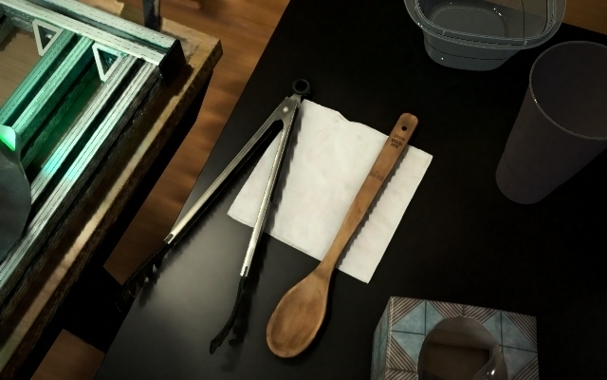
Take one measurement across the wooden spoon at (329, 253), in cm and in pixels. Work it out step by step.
Actual span ~ 26.2 cm
Edge pixels: (278, 356), (388, 136)
Span in pixels = sqrt((388 - 278)**2 + (356 - 136)**2) = 246 px
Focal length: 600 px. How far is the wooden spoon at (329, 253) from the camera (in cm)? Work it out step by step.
Depth = focal length * actual span / span in pixels = 600 * 26.2 / 246 = 63.9 cm
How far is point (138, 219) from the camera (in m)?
1.427
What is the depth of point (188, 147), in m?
1.510
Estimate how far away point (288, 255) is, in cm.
61.8
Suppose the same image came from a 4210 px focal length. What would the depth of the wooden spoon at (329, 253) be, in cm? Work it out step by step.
Depth = focal length * actual span / span in pixels = 4210 * 26.2 / 246 = 448.4 cm
